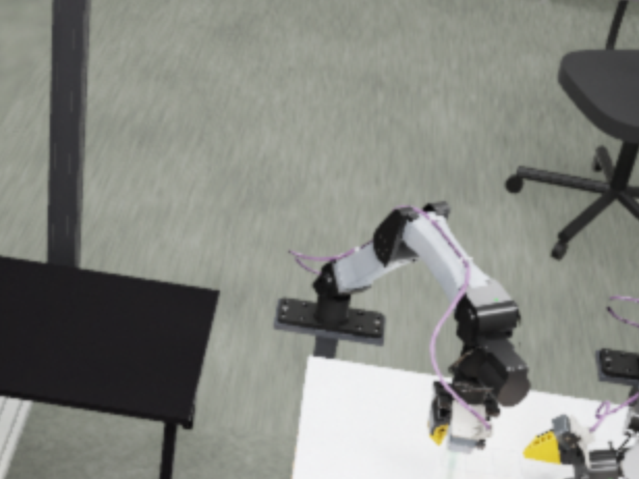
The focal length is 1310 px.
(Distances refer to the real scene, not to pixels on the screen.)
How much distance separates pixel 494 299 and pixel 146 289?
1116 mm

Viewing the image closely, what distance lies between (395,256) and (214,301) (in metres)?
0.822

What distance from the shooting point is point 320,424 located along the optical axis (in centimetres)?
226.2

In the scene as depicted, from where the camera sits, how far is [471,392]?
2030 millimetres

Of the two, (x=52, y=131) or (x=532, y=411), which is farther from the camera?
(x=52, y=131)

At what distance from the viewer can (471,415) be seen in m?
2.015

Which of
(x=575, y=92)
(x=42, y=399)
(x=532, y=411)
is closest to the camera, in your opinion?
(x=532, y=411)

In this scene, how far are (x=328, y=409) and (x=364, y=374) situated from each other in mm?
124

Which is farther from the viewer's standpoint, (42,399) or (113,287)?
(113,287)

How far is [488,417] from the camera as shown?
6.756ft

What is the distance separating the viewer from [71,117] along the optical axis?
125.55 inches

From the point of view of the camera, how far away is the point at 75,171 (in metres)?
3.269

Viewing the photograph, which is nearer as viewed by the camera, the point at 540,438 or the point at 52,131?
the point at 540,438

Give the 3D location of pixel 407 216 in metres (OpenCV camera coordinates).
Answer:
(0.141, -0.036, 2.102)

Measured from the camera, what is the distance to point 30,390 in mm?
2572

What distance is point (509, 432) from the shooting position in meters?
2.312

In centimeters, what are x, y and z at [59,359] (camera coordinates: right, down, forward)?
(-52.9, 24.4, 265.9)

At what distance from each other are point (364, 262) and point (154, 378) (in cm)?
59.9

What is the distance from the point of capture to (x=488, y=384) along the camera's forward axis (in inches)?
77.34

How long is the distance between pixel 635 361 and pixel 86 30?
1477 millimetres

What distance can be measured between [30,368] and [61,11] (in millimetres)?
886

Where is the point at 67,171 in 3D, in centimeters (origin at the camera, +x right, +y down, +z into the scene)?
(-63.0, -17.1, 327.1)

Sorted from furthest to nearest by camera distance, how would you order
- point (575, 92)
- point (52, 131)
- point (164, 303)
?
1. point (575, 92)
2. point (52, 131)
3. point (164, 303)
